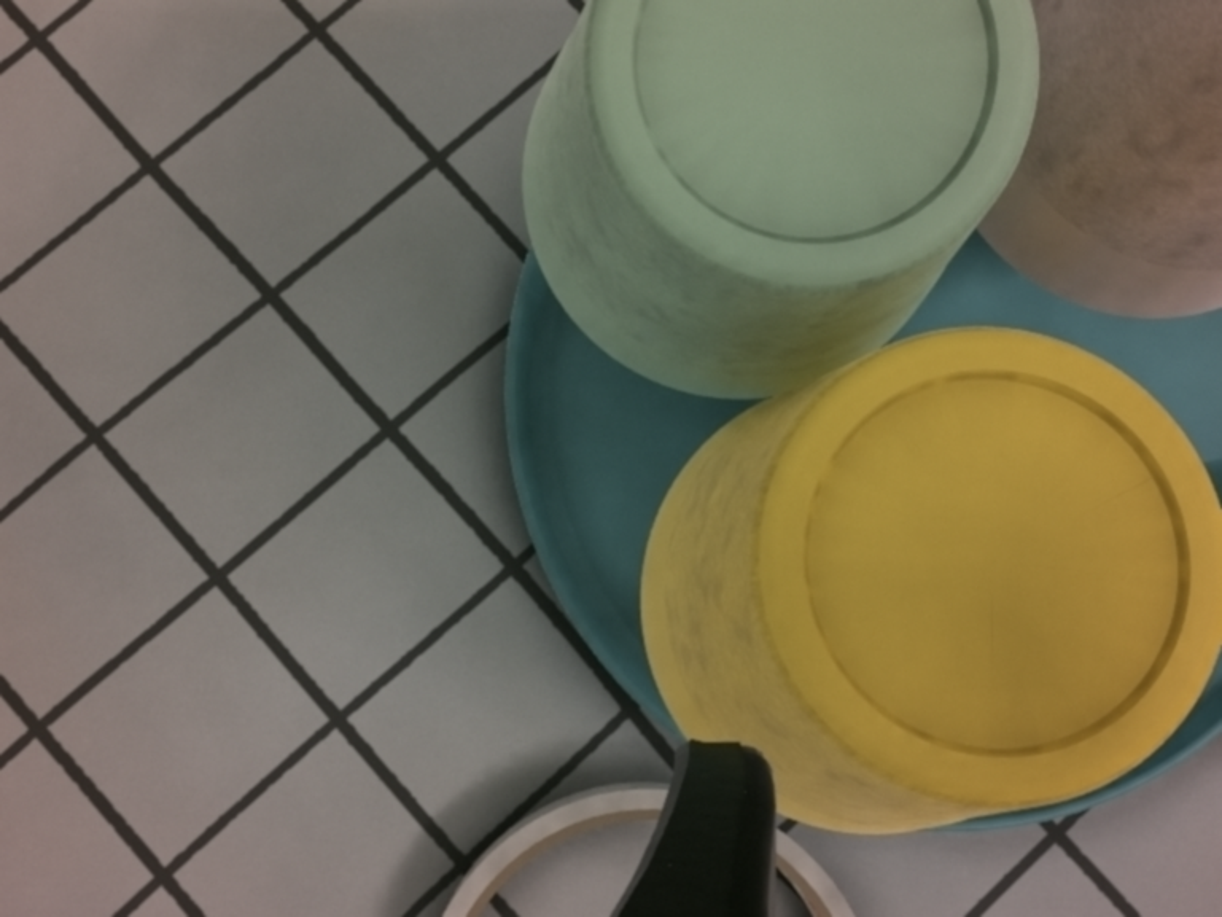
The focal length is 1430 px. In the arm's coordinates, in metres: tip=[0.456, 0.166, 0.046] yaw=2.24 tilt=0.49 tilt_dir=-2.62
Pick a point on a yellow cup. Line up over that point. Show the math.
Yellow cup: pixel (1054, 629)
Spot straight below the gripper: (1032, 779)
Offset right in the image ≈ 0.004 m
Offset up in the image ≈ 0.017 m
Image right, in the arm's axes = (cos(yaw), sin(yaw)) = (cos(2.24), sin(2.24)) = (-0.620, 0.784)
Image up, in the arm's axes = (-sin(yaw), cos(yaw)) = (-0.784, -0.620)
Move = offset right · image right + offset up · image up = 0.004 · (-0.620, 0.784) + 0.017 · (-0.784, -0.620) = (-0.016, -0.007) m
Goal = tip + move = (0.456, 0.166) + (-0.016, -0.007) = (0.440, 0.159) m
Length of the move = √((-0.016)² + (-0.007)²) = 0.017 m
Already lined up (within 0.02 m)? 0.017 < 0.02, so yes
